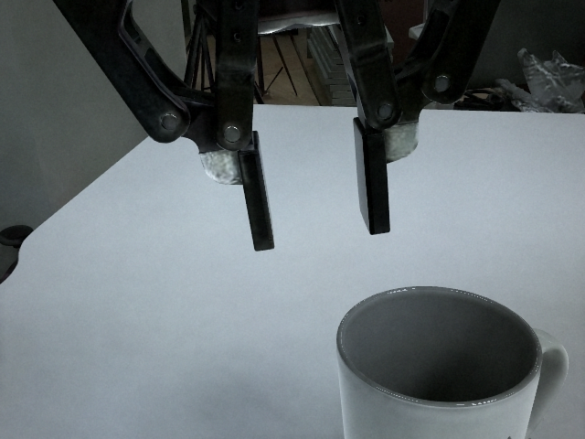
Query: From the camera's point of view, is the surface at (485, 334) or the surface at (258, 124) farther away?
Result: The surface at (258, 124).
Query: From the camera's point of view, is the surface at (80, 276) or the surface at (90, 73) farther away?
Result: The surface at (90, 73).
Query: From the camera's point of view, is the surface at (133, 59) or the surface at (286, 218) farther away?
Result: The surface at (286, 218).
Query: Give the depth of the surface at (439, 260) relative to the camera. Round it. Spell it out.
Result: Sixty-one centimetres.
